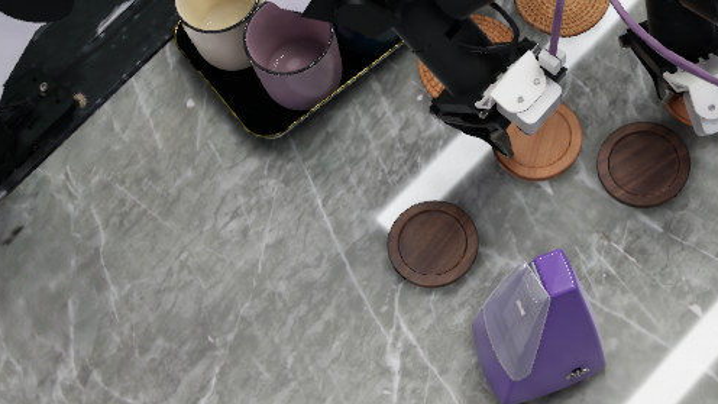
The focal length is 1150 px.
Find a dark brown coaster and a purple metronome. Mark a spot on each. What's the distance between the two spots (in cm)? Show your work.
Dark brown coaster: at (655, 174), depth ≈ 113.9 cm
Purple metronome: at (571, 327), depth ≈ 97.5 cm
Offset across the image ≈ 18.9 cm
Depth offset = 113.9 - 97.5 = 16.4 cm
Straight-line distance = sqrt(offset across the image^2 + depth offset^2) = sqrt(18.9^2 + 16.4^2) = 25.0 cm
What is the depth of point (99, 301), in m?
1.181
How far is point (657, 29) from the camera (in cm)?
100.7
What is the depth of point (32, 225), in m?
1.215
